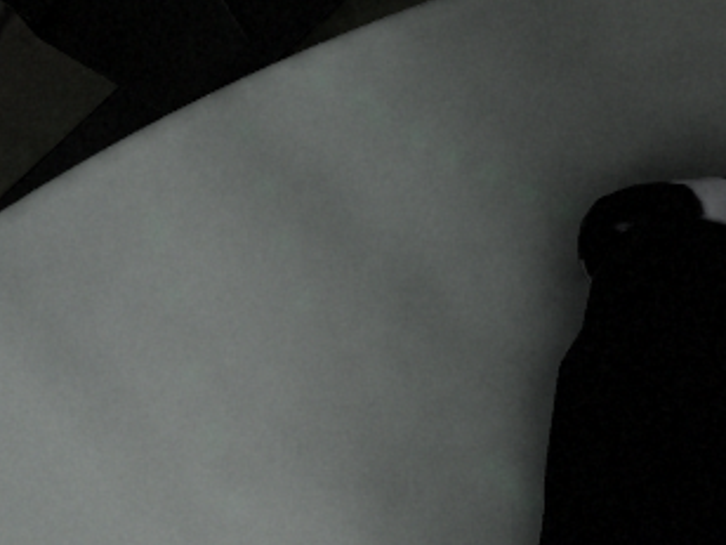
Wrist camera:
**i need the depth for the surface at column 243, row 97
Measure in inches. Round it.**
8 inches

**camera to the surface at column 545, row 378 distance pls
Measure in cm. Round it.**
21 centimeters

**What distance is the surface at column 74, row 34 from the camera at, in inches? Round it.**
20 inches

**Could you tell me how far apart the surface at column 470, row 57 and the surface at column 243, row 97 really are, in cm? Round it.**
5 centimeters

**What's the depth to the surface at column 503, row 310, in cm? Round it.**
21 centimeters

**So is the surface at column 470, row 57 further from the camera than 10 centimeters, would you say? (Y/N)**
Y

